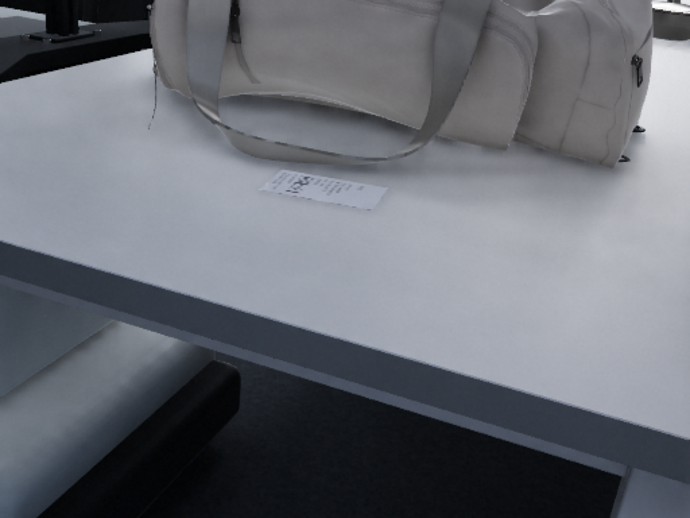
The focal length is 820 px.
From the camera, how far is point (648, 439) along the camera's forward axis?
38.8 cm

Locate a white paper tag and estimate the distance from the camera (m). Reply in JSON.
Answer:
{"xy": [318, 186], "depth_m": 0.640}

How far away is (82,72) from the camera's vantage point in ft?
3.02

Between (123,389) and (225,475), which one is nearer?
(123,389)

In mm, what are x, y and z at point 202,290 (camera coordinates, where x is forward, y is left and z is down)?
(469, 82, 18)

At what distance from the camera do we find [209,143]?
0.72 metres

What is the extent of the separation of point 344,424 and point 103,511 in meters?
0.57

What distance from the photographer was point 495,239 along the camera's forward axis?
581 mm

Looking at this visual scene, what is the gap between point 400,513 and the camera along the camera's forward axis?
1403mm

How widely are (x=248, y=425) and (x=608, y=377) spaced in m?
1.24

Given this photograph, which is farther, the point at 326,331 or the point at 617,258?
the point at 617,258

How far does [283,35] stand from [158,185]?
21.4cm

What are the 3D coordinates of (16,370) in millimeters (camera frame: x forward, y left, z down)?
(1201, 483, 164)

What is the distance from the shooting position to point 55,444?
1.13m

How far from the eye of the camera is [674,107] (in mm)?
1045

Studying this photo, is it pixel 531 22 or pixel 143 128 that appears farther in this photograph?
pixel 143 128

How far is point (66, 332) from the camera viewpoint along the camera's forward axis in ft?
4.24

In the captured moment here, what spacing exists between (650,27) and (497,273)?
0.39 metres
